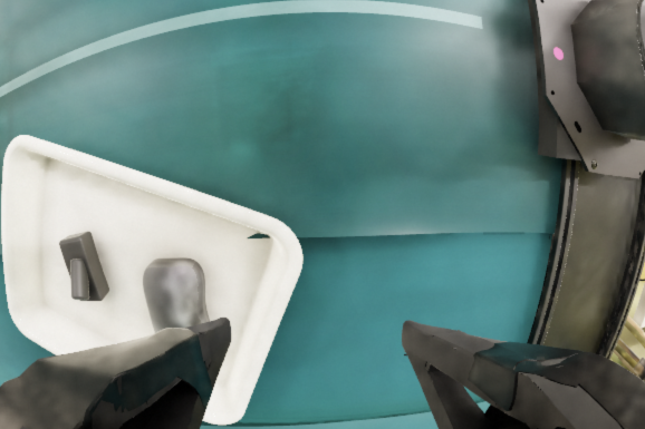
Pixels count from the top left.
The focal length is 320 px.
Q: How far must the arm move sideways so the gripper is aligned with the dark grey block?
A: It comes to 211 mm left.
Q: I want to know how far the dark grey block is from the camera.
A: That's 240 mm.
Q: Okay so which is closer to the fingers, the surface at 432,275 or the surface at 499,328?
A: The surface at 432,275.
Q: Gripper needs to face the surface at 131,228. What's the shift across and up/down?
A: Roughly 162 mm left and 1 mm up.
Q: How far is the surface at 131,228 beyond where the jaws currently end, along the gripper axis?
A: About 139 mm along the axis.
